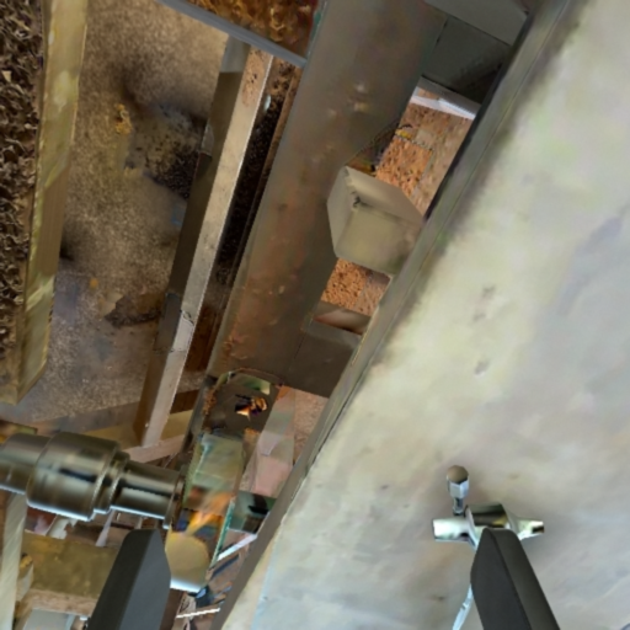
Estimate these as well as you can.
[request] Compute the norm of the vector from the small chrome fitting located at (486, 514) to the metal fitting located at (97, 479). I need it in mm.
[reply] 239
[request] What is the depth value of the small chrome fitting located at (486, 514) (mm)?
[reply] 202
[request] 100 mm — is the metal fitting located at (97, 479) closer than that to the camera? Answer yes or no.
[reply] No.
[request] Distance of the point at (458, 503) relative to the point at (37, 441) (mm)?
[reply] 273
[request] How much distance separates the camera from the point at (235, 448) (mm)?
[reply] 299
